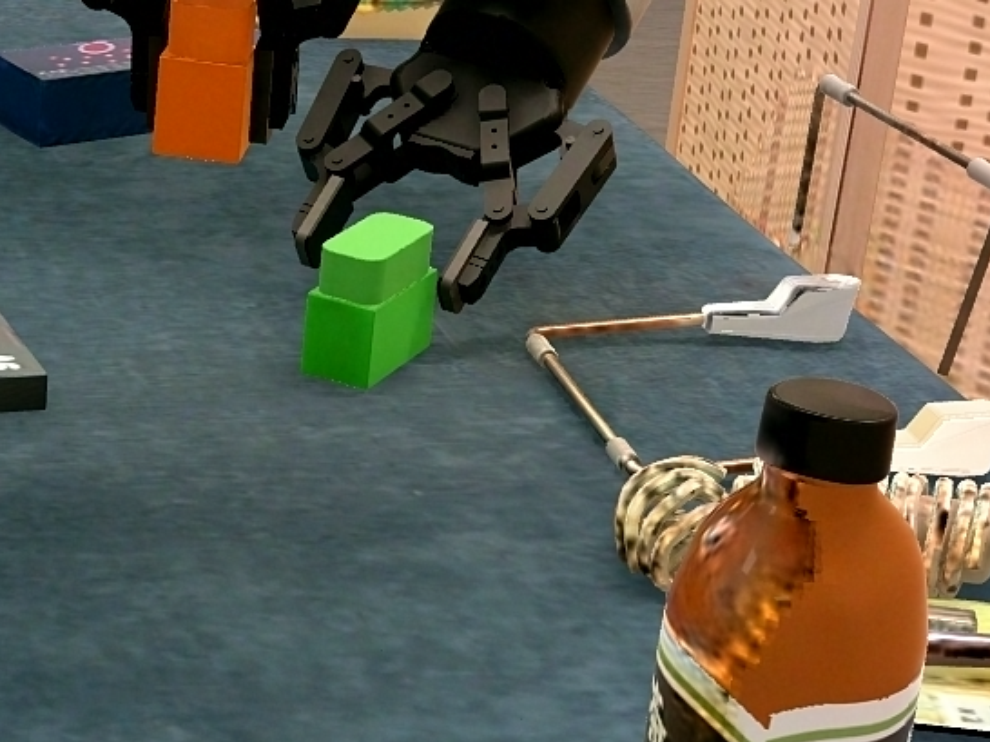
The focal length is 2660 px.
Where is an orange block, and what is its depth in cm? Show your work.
Pixel: (218, 46)
Edge pixels: (158, 76), (251, 82)
Size in the image = sqrt((251 - 158)^2 + (82 - 76)^2) = 93 px
Physical size ≈ 3.3 cm
Distance from the camera = focal length * physical size / size in the image = 2660 * 3.3 / 93 = 94.4 cm
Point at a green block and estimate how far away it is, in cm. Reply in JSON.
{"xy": [365, 260], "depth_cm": 108.1}
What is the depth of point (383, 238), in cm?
110.6
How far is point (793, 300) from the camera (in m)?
1.179
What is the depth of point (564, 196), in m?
1.136
